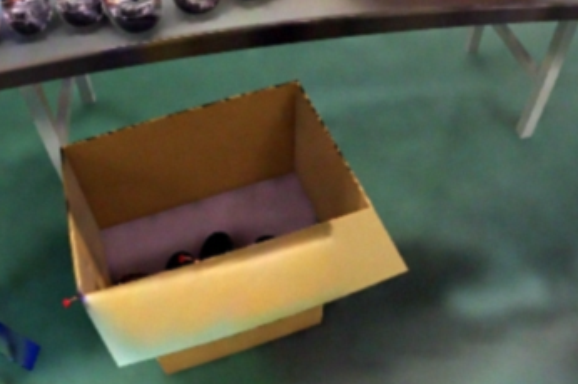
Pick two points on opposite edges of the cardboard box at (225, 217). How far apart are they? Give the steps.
Physical span ≈ 47.1 cm
Endpoints: (73, 263), (355, 178)
Span in the image = √((355 − 73)² + (263 − 178)²) = 295 px
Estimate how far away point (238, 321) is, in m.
0.747
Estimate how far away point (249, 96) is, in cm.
97.6
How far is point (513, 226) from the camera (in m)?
1.422
